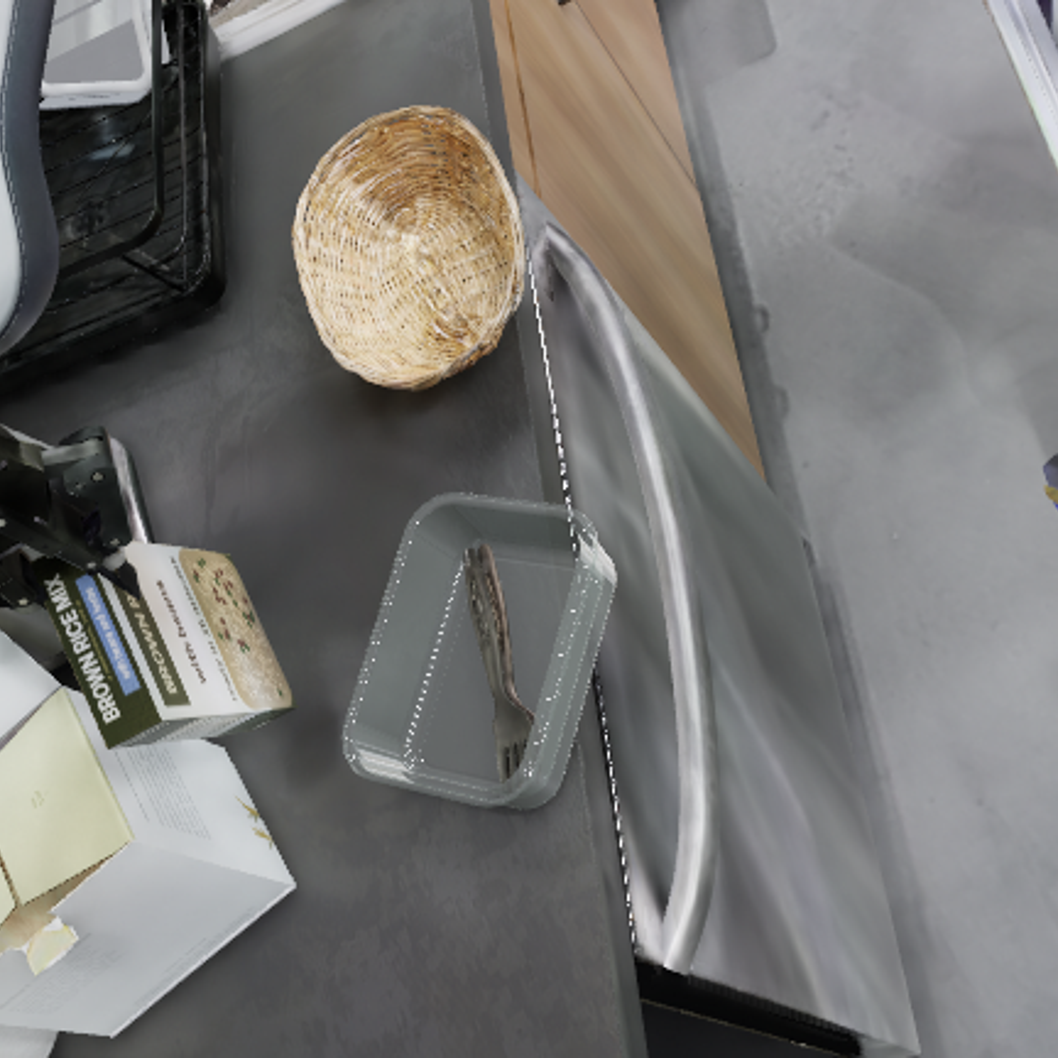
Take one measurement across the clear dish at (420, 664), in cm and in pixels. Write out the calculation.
Real size ≈ 17.8 cm
Edge pixels: (441, 798), (521, 499)
Size in the image = √((521 - 441)² + (798 - 499)²) = 310 px
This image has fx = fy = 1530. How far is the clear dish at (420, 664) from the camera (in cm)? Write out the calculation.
Depth = focal length · real size / size in the image = 1530 · 17.8 / 310 = 87.9 cm
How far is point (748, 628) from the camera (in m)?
1.331
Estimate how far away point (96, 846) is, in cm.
81.9
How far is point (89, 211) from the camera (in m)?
1.239
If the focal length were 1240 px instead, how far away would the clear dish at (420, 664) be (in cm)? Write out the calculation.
Depth = focal length · real size / size in the image = 1240 · 17.8 / 310 = 71.2 cm
